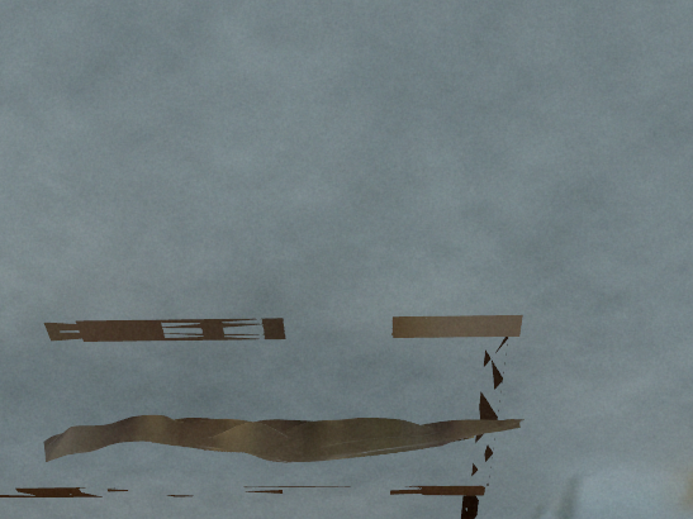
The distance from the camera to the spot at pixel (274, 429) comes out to 946 millimetres.
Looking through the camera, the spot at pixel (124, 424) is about 959 millimetres away.
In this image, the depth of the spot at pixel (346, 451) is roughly 931 millimetres.
